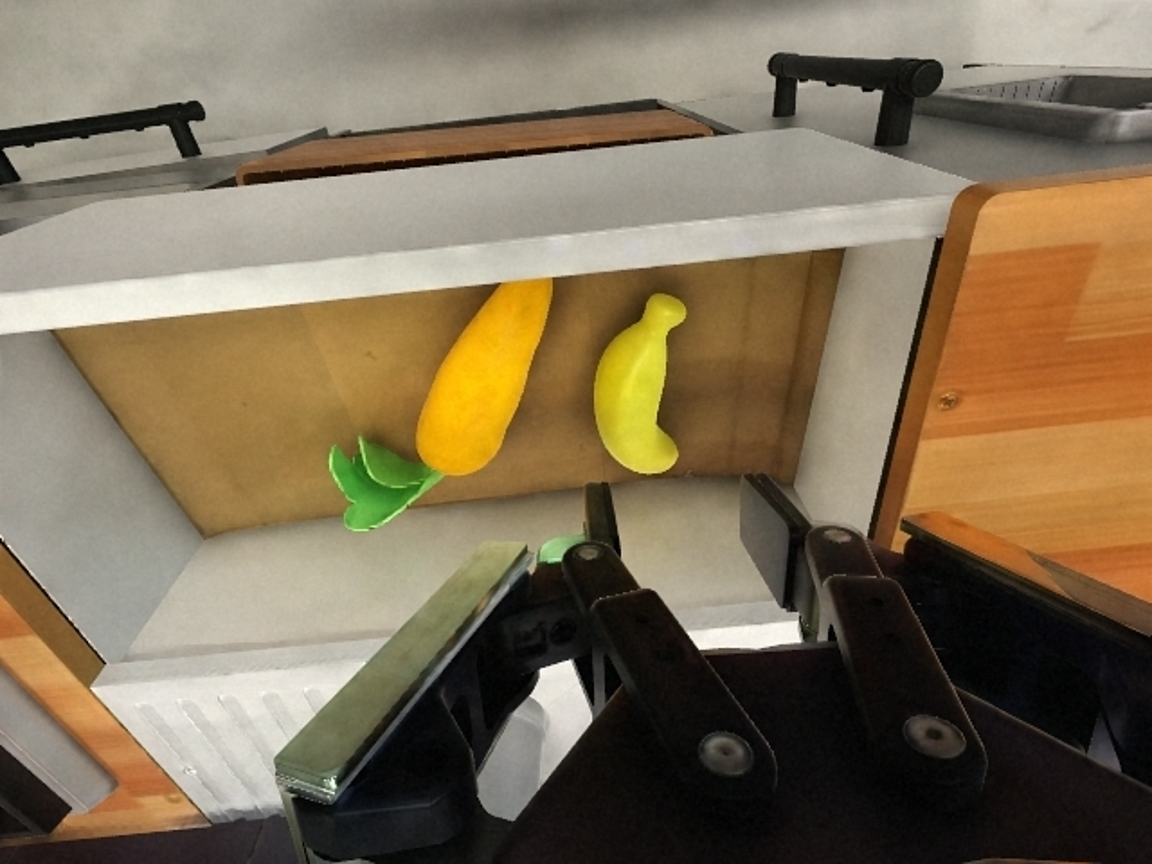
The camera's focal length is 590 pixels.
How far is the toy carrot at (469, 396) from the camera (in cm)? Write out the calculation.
Real size ~ 12.3 cm
Edge pixels: (343, 518), (545, 323)
Size in the image = sqrt((545 - 343)**2 + (518 - 323)**2) = 281 px
Depth = focal length * real size / size in the image = 590 * 12.3 / 281 = 25.8 cm
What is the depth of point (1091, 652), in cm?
9.2
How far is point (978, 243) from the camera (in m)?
0.159
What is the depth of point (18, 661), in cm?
23.2
